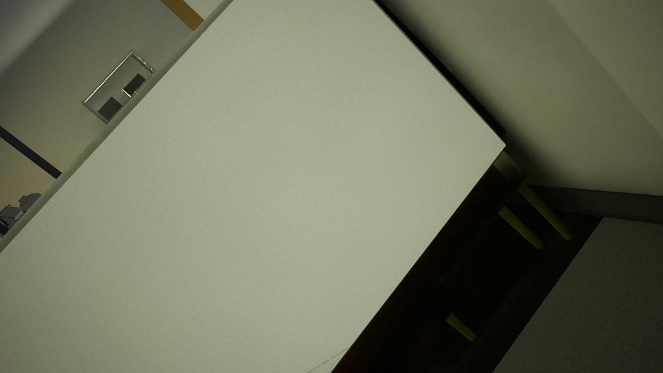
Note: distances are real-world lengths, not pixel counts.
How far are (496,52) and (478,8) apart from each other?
13.0 cm

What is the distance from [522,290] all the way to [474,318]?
0.545 ft

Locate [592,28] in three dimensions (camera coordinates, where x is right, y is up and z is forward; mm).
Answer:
(484, 294, 1164)

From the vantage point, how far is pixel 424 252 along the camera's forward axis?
1544mm

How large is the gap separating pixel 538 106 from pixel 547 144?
16.0 cm

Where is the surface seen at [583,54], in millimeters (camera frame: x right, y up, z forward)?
(476, 249, 1186)

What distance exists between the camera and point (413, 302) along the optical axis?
5.081 feet

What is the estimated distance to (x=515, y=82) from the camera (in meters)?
1.434

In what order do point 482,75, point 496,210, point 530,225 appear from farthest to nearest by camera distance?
1. point 530,225
2. point 496,210
3. point 482,75

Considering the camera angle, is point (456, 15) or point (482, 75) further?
point (482, 75)

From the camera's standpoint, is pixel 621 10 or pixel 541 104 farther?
pixel 541 104

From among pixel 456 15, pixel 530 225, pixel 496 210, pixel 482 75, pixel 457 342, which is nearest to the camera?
pixel 456 15

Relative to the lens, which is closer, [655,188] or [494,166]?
[655,188]

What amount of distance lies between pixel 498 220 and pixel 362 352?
2.586 feet

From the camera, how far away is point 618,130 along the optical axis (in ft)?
4.312

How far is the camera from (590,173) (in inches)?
60.83

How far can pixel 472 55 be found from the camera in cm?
146.3

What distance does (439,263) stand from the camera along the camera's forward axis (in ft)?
5.140

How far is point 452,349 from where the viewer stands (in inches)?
70.08

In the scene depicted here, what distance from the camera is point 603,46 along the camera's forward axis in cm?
117.4

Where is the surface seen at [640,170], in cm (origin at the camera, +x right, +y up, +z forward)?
(68.2, 3.5, 138.4)

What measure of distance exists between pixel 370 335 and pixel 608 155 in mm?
693

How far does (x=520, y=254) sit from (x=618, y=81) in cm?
76.9
